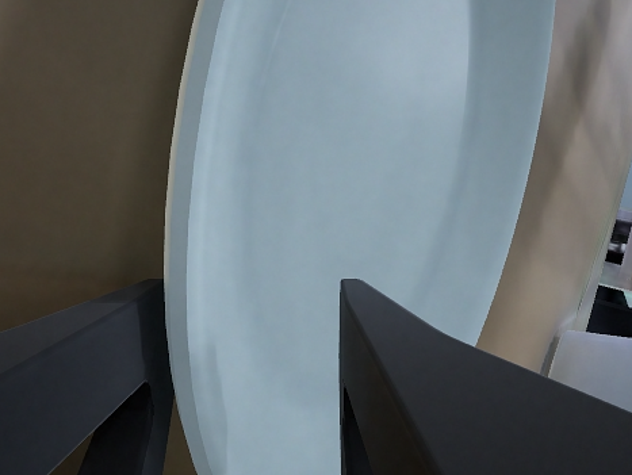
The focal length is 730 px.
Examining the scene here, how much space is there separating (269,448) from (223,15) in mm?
73

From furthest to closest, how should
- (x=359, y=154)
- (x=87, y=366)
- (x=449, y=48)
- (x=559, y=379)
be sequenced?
(x=559, y=379), (x=449, y=48), (x=359, y=154), (x=87, y=366)

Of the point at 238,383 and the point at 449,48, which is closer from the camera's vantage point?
the point at 238,383

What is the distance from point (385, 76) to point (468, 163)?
61mm

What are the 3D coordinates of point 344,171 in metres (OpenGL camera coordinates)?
(0.005, 0.012, -0.132)

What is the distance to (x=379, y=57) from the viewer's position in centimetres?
13.4

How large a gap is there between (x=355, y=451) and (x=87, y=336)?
0.03m

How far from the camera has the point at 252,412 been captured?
4.46 inches

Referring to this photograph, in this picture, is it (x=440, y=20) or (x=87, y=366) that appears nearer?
(x=87, y=366)

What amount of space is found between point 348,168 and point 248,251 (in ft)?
0.10

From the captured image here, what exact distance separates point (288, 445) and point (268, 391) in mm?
12

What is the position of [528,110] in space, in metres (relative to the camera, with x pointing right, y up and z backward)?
(0.057, 0.034, -0.197)

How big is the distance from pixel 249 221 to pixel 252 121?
0.01 meters

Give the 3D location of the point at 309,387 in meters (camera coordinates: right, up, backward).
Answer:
(-0.001, -0.029, -0.140)

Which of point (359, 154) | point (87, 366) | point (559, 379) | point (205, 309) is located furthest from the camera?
point (559, 379)

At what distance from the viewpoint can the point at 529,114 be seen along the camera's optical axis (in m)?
0.20

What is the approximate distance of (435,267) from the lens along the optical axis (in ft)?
0.62

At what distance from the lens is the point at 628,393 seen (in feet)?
1.30

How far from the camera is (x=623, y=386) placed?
1.311ft

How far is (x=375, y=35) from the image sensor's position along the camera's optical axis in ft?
0.43

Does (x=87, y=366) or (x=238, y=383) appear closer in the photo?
(x=87, y=366)

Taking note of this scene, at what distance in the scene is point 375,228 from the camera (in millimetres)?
151

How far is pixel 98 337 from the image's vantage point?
0.07 m
